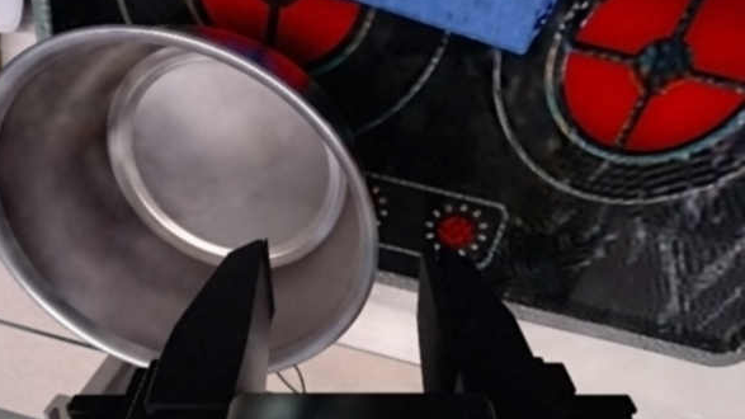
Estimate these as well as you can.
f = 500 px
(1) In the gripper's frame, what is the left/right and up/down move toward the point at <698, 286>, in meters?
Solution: right 0.123; down 0.036
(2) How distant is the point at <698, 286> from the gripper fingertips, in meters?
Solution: 0.134
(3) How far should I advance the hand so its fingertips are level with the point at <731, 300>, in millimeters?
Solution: 36
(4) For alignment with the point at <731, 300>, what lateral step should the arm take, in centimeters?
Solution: right 13.5
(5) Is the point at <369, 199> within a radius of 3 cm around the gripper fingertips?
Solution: Yes.
